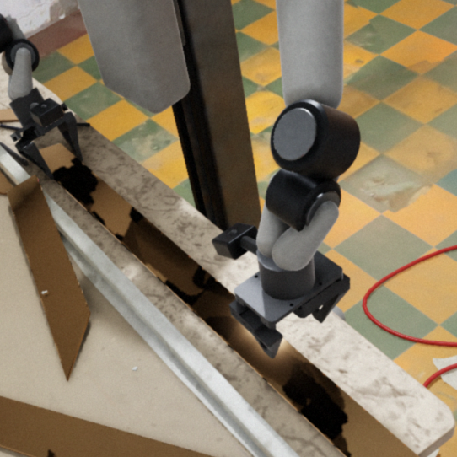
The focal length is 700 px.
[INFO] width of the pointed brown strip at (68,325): 6 centimetres.
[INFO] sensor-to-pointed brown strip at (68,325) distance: 93 centimetres.
